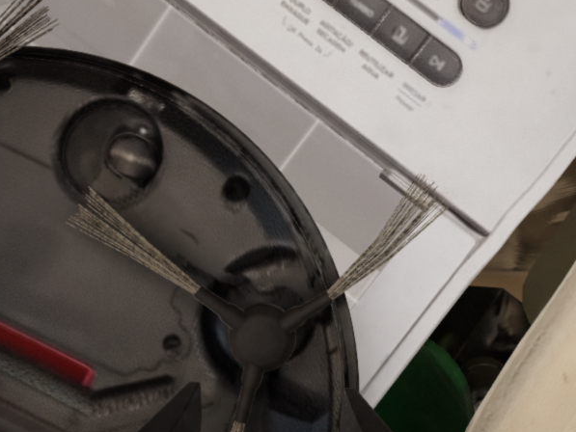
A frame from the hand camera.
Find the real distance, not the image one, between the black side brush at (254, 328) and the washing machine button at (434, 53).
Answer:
About 176 millimetres
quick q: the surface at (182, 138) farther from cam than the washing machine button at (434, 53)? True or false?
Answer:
False
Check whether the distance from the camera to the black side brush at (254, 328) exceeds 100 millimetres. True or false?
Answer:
True
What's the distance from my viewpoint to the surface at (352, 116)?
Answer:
About 229 millimetres
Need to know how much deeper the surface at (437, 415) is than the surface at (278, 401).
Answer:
About 412 millimetres
